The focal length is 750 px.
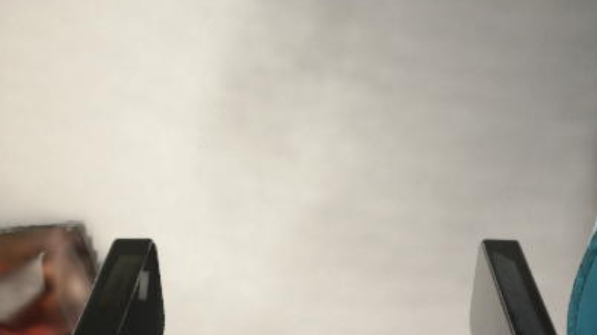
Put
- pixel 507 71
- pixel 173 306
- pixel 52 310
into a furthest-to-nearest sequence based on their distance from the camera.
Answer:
pixel 173 306
pixel 52 310
pixel 507 71

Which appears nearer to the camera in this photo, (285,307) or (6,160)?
(6,160)

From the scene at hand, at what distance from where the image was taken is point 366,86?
0.229 meters

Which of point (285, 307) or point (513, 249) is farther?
point (285, 307)

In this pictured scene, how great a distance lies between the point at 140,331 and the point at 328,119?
12.2 centimetres

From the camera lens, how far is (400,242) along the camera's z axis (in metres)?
0.265

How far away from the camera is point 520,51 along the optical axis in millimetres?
222

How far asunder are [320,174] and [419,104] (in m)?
0.041

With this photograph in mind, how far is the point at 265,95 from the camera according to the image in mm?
230

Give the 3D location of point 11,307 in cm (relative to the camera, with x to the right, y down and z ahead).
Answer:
(-9.7, 4.8, 25.7)

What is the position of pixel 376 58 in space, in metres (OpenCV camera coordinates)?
(0.023, -0.033, 0.223)

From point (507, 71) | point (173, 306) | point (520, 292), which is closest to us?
point (520, 292)

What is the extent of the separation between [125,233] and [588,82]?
0.161m

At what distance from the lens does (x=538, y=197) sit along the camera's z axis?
0.254 meters

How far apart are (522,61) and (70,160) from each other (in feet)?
0.477

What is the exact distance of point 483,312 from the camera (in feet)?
0.434

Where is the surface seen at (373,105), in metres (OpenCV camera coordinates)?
(0.023, -0.019, 0.233)

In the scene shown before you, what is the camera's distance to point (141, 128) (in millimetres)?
237

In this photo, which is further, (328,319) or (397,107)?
(328,319)

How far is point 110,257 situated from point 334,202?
0.132 m

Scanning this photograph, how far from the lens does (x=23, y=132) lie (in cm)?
23.7

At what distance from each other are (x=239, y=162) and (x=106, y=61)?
0.053m

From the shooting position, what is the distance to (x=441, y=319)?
0.945 feet
